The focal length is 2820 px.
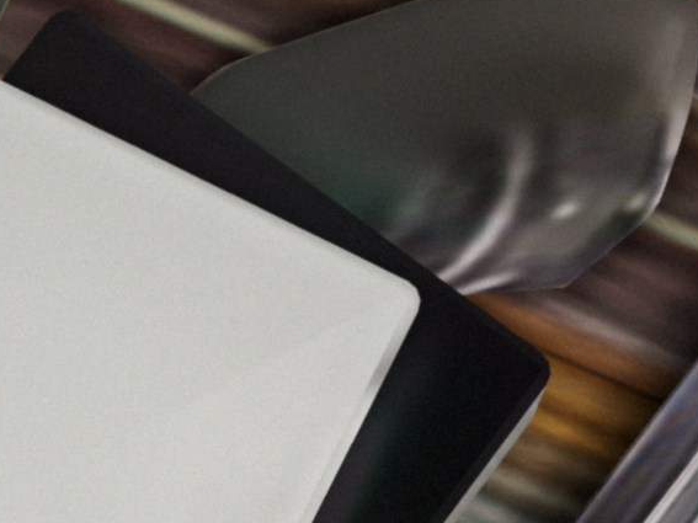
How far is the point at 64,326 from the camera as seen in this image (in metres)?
0.50

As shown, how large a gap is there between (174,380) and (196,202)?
0.03 m

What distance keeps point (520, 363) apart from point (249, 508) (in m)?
0.05

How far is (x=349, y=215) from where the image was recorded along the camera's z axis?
0.51 meters

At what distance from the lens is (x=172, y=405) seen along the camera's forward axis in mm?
499

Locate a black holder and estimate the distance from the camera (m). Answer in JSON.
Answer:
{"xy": [451, 441], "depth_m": 0.500}

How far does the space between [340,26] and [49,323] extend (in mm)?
103

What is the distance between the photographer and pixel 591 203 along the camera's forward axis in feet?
1.82

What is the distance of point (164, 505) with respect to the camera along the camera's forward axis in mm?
497

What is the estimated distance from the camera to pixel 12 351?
50.2cm

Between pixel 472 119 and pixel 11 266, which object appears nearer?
pixel 11 266

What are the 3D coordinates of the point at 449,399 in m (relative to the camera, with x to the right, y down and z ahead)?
(0.018, 0.024, 0.501)

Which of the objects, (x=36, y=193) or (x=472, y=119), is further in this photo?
(x=472, y=119)

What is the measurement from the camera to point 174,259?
503 millimetres

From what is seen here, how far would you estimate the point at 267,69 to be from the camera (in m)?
0.57

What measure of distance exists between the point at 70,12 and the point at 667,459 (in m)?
0.14

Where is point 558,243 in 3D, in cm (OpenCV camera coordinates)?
(4.1, -0.4, 55.6)
